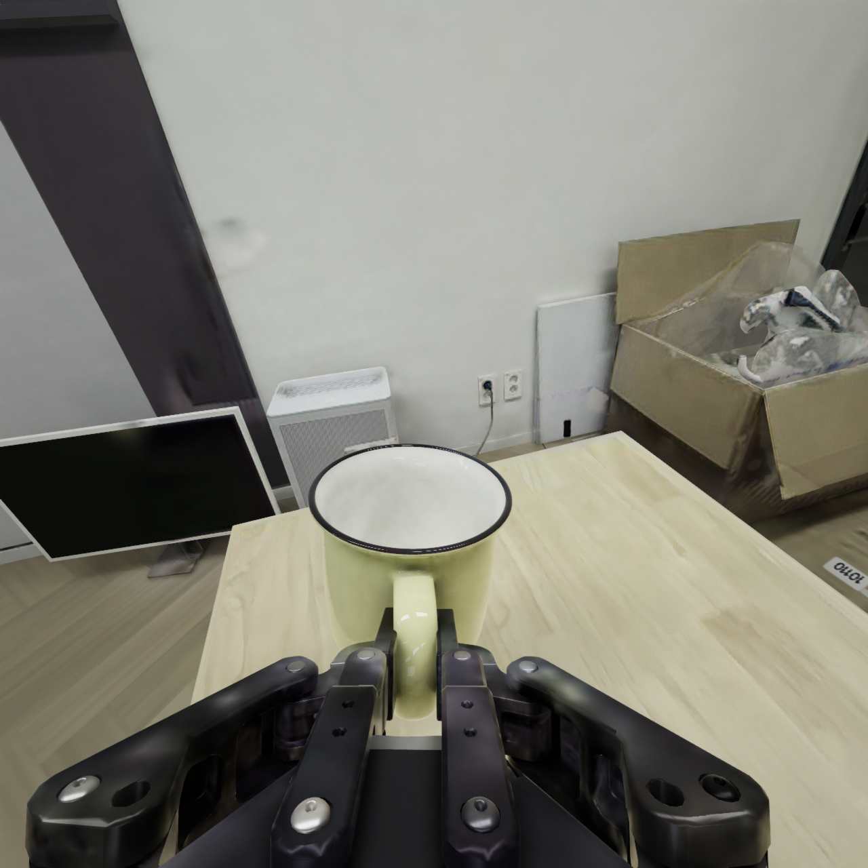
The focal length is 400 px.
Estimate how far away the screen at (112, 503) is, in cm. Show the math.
True size: about 72.2 cm
Edges: (11, 518), (268, 481)
Size in pixels = sqrt((268 - 11)^2 + (518 - 481)^2) = 260 px
Depth = focal length * true size / size in pixels = 400 * 72.2 / 260 = 111.1 cm
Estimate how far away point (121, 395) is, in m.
1.269
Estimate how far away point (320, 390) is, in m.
1.273
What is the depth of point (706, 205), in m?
1.446
